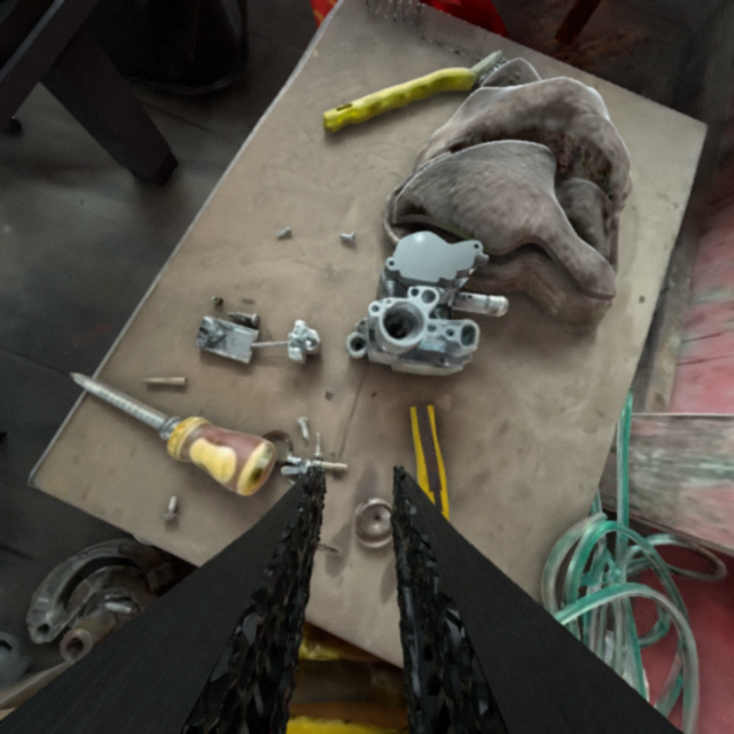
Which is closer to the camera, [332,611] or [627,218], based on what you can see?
[332,611]

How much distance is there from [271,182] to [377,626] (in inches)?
12.43

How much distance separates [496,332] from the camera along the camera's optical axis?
0.205 m

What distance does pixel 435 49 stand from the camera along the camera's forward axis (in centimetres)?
24.2

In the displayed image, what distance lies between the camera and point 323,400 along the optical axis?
19.2cm

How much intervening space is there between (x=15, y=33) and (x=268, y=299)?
22.6 cm

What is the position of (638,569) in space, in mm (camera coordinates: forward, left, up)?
(208, -202, -151)

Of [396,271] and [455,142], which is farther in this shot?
[455,142]

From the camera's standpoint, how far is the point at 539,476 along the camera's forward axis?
0.191m

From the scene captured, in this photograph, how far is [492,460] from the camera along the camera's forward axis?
0.191 metres

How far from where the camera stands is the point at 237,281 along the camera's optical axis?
0.202 metres

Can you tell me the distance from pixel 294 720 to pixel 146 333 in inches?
11.69

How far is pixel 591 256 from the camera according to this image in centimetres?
16.9

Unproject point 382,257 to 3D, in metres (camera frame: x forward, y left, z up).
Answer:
(0.210, -0.012, 0.082)

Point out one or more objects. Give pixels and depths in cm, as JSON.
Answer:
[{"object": "crumpled brown rag", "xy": [530, 186], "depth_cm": 15.5}, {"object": "brake shoe", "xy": [49, 616], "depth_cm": 24.1}]

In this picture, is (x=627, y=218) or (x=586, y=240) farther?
(x=627, y=218)

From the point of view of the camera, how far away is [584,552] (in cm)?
16.1

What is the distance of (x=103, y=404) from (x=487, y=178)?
0.277 metres
